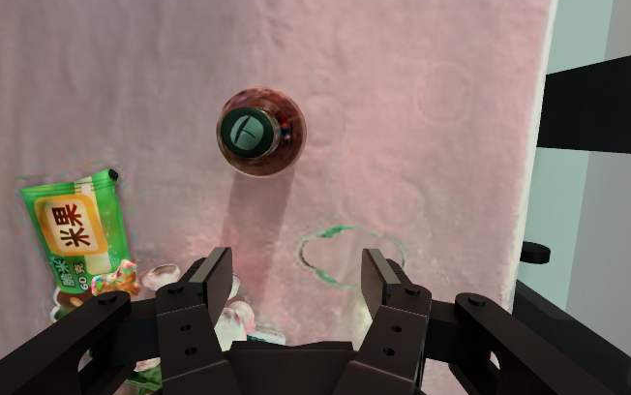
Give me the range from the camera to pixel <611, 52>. Close to 106.1 cm.
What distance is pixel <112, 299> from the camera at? It's roughly 9.4 cm from the lens.
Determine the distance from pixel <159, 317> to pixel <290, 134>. roughly 15.1 cm
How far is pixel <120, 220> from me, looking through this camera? Around 36.2 cm.
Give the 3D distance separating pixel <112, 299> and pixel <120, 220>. Close to 31.6 cm.
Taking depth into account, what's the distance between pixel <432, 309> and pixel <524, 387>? Roughly 3.2 cm.
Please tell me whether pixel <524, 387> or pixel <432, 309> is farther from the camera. Probably pixel <432, 309>.
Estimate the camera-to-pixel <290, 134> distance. 20.9 cm.
